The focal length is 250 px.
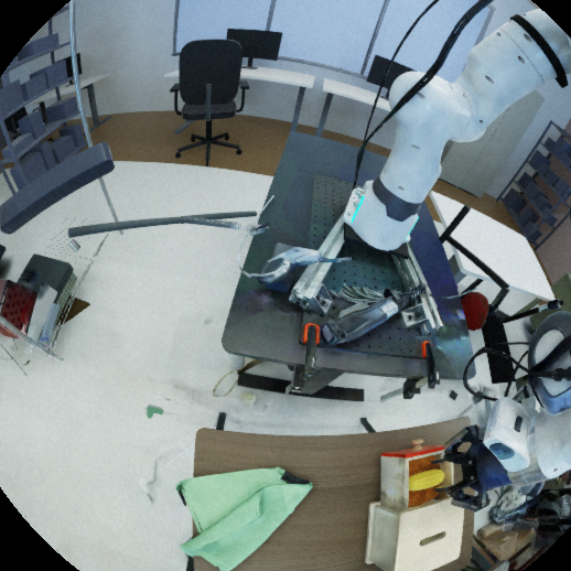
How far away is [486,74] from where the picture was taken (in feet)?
0.588

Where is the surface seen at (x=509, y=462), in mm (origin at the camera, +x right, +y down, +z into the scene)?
(233, 191, 139)

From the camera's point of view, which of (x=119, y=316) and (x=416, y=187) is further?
(x=119, y=316)

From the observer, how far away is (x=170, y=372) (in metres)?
1.059

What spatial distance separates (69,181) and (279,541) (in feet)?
2.034

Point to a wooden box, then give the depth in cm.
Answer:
(417, 534), 21.9 cm

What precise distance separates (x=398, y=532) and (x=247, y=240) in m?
1.554

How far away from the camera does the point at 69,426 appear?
779 millimetres

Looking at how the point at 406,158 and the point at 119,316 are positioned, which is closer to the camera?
the point at 406,158

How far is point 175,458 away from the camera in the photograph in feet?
2.778

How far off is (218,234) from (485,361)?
2.052m

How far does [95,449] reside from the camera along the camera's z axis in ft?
2.502

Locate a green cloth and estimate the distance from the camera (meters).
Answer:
[234,512], 0.296 meters

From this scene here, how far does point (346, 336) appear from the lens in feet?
1.393

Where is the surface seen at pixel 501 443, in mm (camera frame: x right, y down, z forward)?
(214, 163, 149)

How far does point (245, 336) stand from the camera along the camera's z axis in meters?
0.452

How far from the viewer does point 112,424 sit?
0.855 m

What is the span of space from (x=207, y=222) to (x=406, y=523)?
0.615 m

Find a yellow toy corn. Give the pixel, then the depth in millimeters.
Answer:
[432,477], 293 millimeters

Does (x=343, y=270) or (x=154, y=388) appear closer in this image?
(x=343, y=270)
